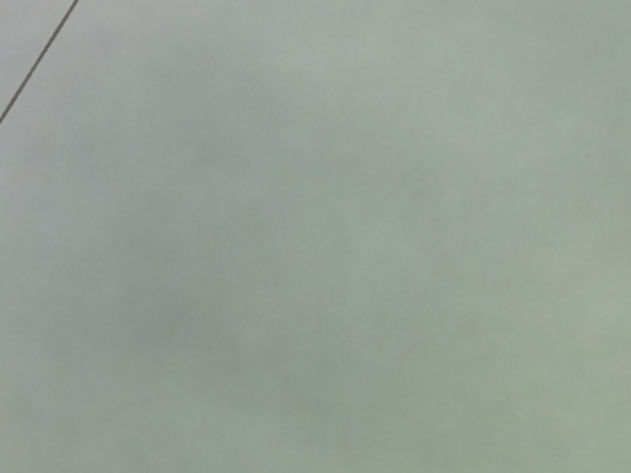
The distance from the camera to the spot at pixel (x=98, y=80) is 10.0 inches.
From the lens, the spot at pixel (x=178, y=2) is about 10.0 inches away.
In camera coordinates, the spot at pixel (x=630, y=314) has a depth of 9.4 inches.
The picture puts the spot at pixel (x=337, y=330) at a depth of 9.6 inches.
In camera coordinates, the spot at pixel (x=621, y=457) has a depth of 9.3 inches.
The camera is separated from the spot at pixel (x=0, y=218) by 10.0 inches.
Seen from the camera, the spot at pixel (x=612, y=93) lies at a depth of 9.6 inches.
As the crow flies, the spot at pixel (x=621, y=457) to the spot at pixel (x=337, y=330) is 2.9 inches.
